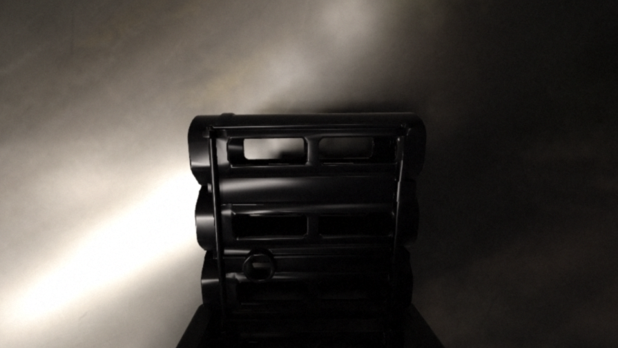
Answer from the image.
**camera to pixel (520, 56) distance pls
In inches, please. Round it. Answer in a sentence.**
Seen from the camera, pixel (520, 56) lies at a depth of 4 inches.

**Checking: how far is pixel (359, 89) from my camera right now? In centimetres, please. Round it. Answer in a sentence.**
Pixel (359, 89) is at a depth of 10 centimetres.

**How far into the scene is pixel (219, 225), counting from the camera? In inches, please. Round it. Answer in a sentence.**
The range from the camera to pixel (219, 225) is 2 inches.

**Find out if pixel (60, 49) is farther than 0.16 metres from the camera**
no

